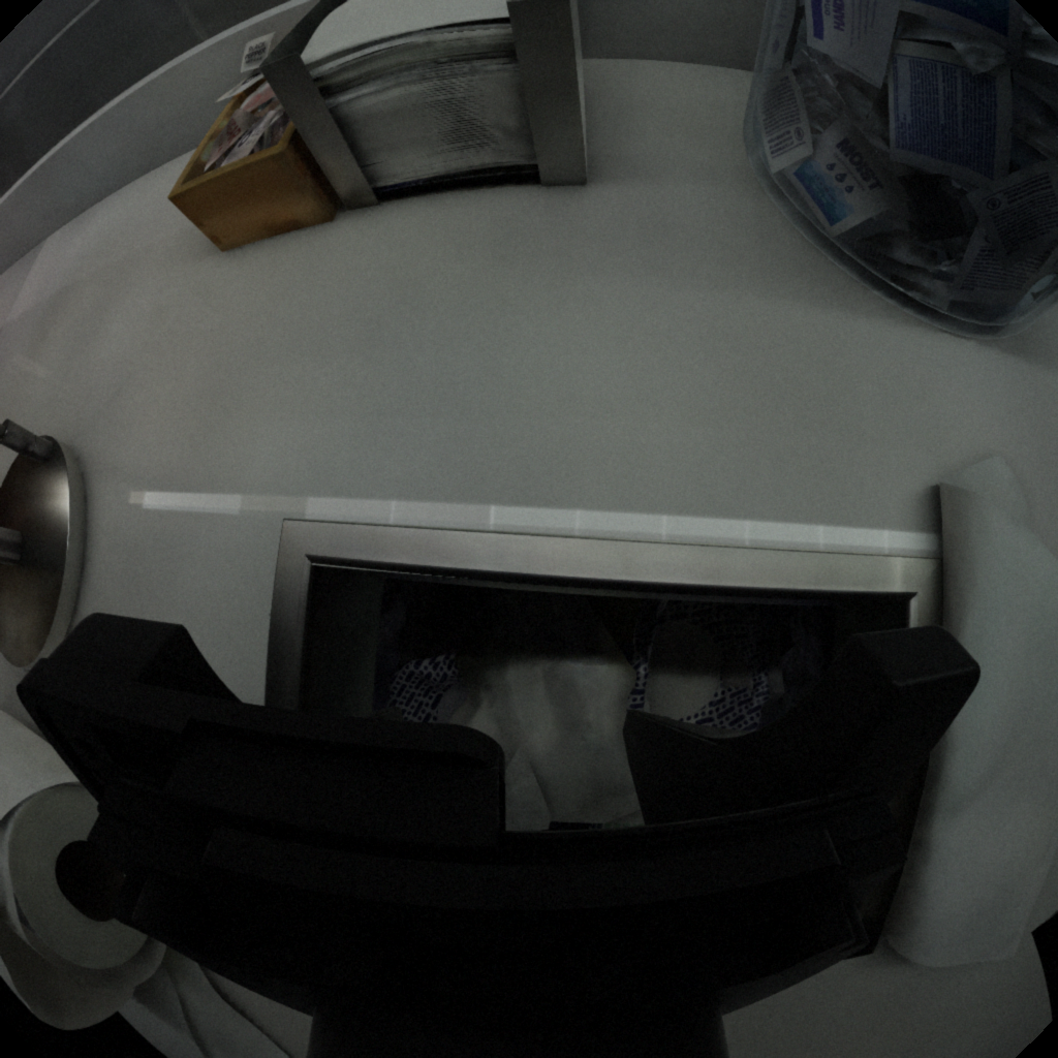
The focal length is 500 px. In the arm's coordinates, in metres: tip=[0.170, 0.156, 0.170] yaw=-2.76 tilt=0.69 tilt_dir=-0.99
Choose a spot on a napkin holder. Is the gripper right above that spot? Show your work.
Napkin holder: pixel (537, 44)
Where the gripper would land: (559, 666)
Offset right in the picture: about 0.016 m (measured parallel to the ground, though from here the point appears left of the landing spot)
Offset up in the picture: about 0.251 m
Picture right, in the arm's axes = (cos(yaw), sin(yaw)) = (cos(-2.76), sin(-2.76)) = (-0.928, -0.372)
Picture up, in the arm's axes = (-sin(yaw), cos(yaw)) = (0.372, -0.928)
Move = offset right * picture right + offset up * picture up = 0.016 * (-0.928, -0.372) + 0.251 * (0.372, -0.928) = (0.079, -0.239) m
Target = tip + move = (0.170, 0.156) + (0.079, -0.239) = (0.249, -0.083) m
Distance to move = sqrt(0.079^2 + (-0.239)^2) = 0.252 m
Lined up (within 0.02 m)? 0.252 >= 0.02, so no
